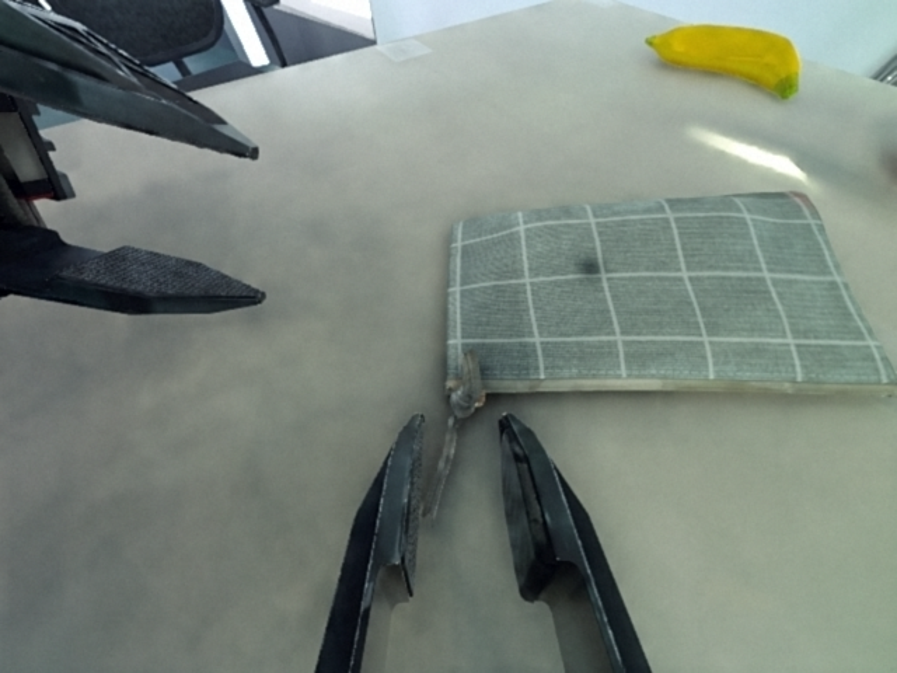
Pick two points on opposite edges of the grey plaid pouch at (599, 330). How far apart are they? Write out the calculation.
Physical span ~ 21.5 cm
Edge pixels: (447, 371), (840, 266)
Span in pixels = sqrt((840 - 447)**2 + (371 - 266)**2) = 407 px
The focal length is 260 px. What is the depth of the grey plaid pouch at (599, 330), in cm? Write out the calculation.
Depth = focal length * physical span / span in pixels = 260 * 21.5 / 407 = 13.7 cm
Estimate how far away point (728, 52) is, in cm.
28.7
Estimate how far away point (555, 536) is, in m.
0.061
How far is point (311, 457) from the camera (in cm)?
12.0
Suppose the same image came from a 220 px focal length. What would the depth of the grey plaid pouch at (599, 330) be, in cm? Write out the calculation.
Depth = focal length * physical span / span in pixels = 220 * 21.5 / 407 = 11.6 cm
